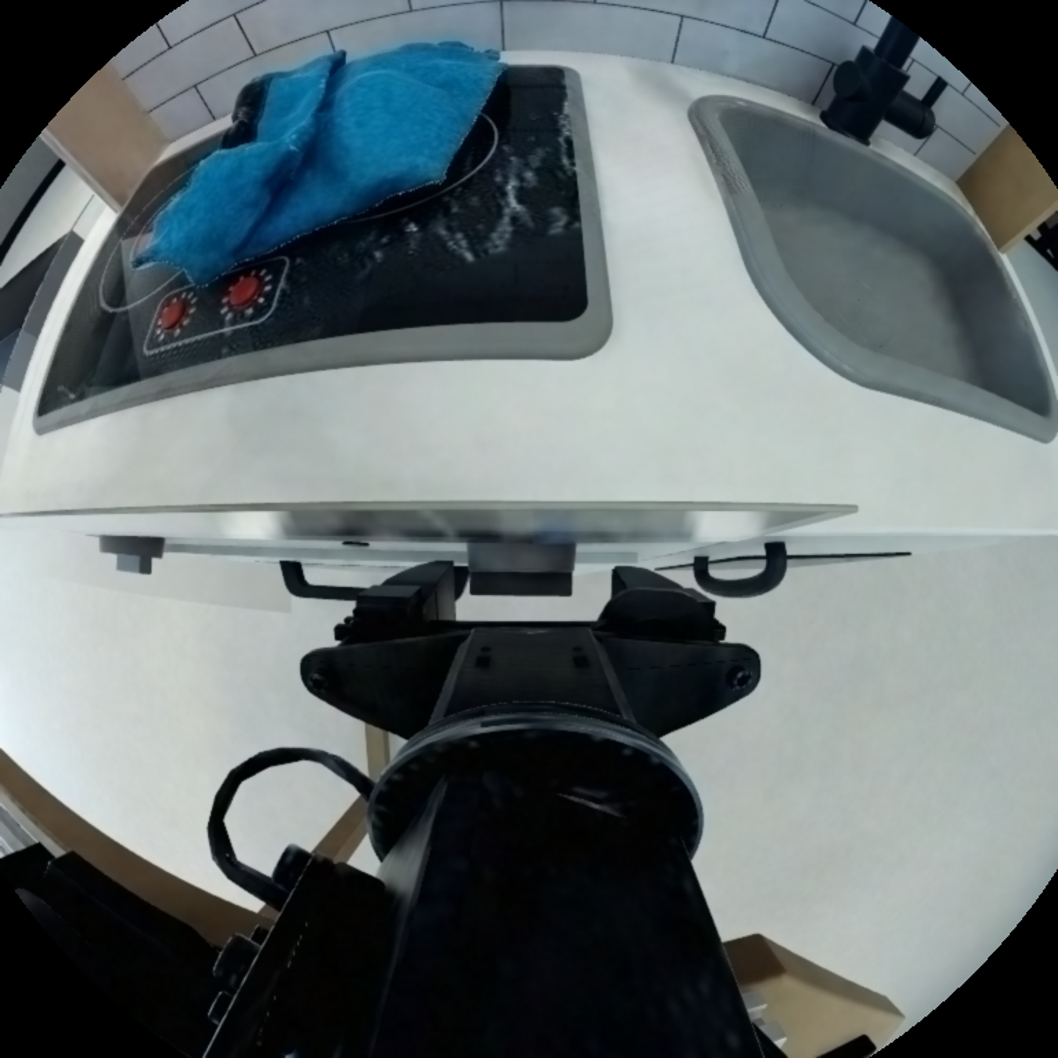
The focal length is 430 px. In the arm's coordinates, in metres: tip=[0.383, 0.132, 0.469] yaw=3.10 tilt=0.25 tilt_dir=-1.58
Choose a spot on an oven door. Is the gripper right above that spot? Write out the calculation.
Oven door: pixel (295, 555)
Where the gripper would land: (532, 586)
Gap right in the picture ~ -0.121 m
Gap up in the picture ~ 0.016 m
Picture right, in the arm's axes = (cos(yaw), sin(yaw)) = (cos(3.10), sin(3.10)) = (-0.999, 0.042)
Picture up, in the arm's axes = (-sin(yaw), cos(yaw)) = (-0.042, -0.999)
Move = gap right * picture right + gap up * picture up = -0.121 * (-0.999, 0.042) + 0.016 * (-0.042, -0.999) = (0.120, -0.021) m
Target = tip + move = (0.383, 0.132) + (0.120, -0.021) = (0.503, 0.111) m
Distance to move = sqrt(0.120**2 + (-0.021)**2) = 0.122 m
Lined up (within 0.02 m)? 0.122 >= 0.02, so no
